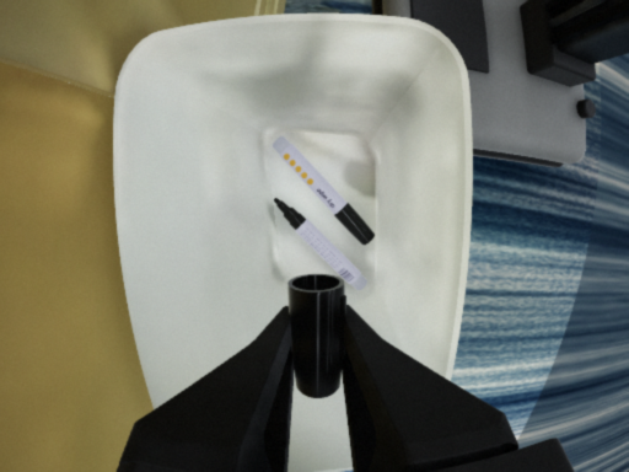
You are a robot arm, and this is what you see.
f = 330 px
Query: depth of the black marker cap at 310,312
Report lengths in meters. No need to be exact.
Result: 0.10
Query: How far apart, point to point, are the black marker cap at 310,312 and the spot at pixel 452,279, in meters? No need to be exact.
Result: 0.07
Query: What's the distance from my viewpoint to the spot at pixel 385,236, in meters? No need to be exact.
Result: 0.27
Query: Estimate the camera's range to the spot at pixel 541,130. Report lengths in meters. No need to be exact.
Result: 0.50
